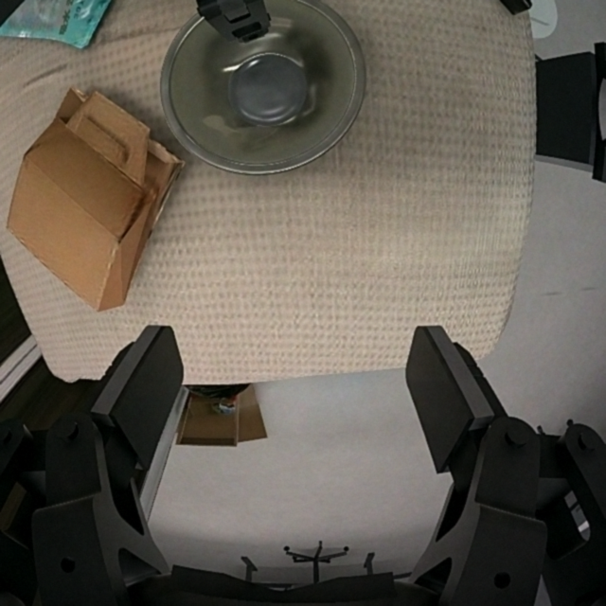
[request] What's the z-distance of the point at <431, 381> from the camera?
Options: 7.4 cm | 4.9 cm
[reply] 7.4 cm
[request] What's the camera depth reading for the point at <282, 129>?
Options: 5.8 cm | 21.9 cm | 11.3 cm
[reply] 21.9 cm
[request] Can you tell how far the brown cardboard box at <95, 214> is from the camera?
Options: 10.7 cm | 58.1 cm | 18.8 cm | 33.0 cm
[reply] 18.8 cm
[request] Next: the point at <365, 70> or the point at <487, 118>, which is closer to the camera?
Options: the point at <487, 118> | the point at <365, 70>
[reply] the point at <365, 70>
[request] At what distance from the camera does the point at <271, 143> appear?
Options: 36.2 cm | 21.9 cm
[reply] 21.9 cm
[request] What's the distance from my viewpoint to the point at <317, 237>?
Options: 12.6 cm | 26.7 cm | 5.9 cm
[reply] 26.7 cm
